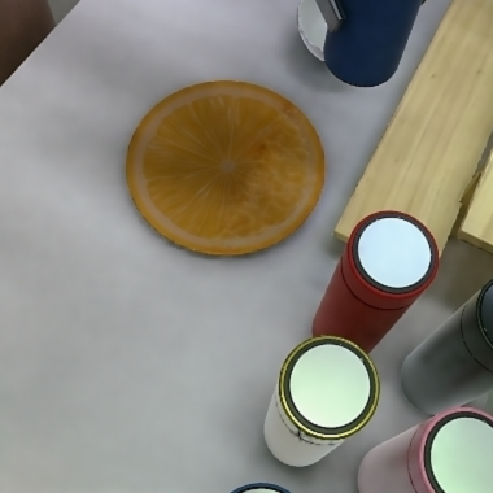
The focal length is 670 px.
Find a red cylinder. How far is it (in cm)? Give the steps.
Location: (375, 274)
Endpoints: (354, 294), (424, 224)
Apparent size = √((424 − 354)² + (294 − 224)²) = 99 px
Real size ≈ 6.9 cm
Distance from the camera = focal length × real size ÷ apparent size = 670 × 6.9 ÷ 99 = 46.7 cm
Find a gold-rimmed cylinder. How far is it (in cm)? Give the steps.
Location: (308, 395)
Endpoints: (289, 427), (365, 351)
Apparent size = √((365 − 289)² + (427 − 351)²) = 107 px
Real size ≈ 6.6 cm
Distance from the camera = focal length × real size ÷ apparent size = 670 × 6.6 ÷ 107 = 41.3 cm
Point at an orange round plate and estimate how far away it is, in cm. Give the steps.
Location: (241, 164)
Endpoints: (126, 168), (325, 168)
Apparent size = 325 − 126 = 199 px
Real size ≈ 20.8 cm
Distance from the camera = focal length × real size ÷ apparent size = 670 × 20.8 ÷ 199 = 70.0 cm
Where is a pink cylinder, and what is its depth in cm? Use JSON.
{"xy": [459, 456], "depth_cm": 40.9}
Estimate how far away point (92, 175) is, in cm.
69.7
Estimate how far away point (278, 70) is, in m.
0.79
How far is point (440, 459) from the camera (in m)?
0.41
